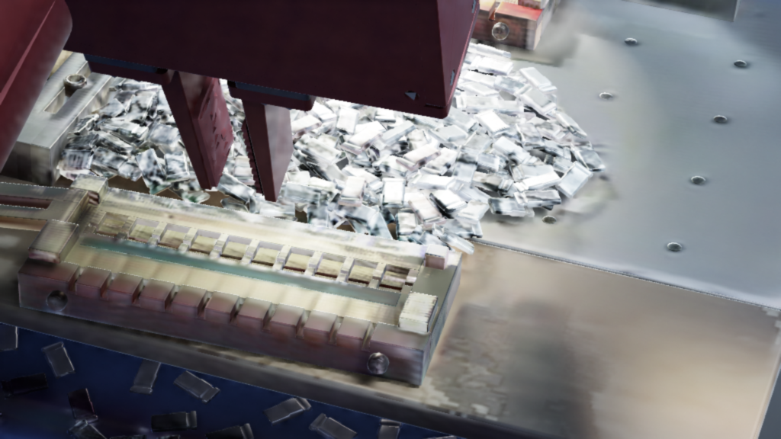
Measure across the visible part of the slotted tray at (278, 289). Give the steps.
Physical size ≈ 14.9 cm
Opposite edges: (36, 237), (446, 317)
Size in the image = √((446 - 36)² + (317 - 237)²) = 418 px
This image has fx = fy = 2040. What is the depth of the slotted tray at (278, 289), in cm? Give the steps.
Distance = focal length · physical size / size in the image = 2040 · 14.9 / 418 = 72.7 cm
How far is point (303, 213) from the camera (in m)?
0.784
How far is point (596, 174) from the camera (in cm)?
81.7
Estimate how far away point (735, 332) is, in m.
0.736
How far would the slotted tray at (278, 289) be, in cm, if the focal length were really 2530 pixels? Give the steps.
Distance = focal length · physical size / size in the image = 2530 · 14.9 / 418 = 90.2 cm
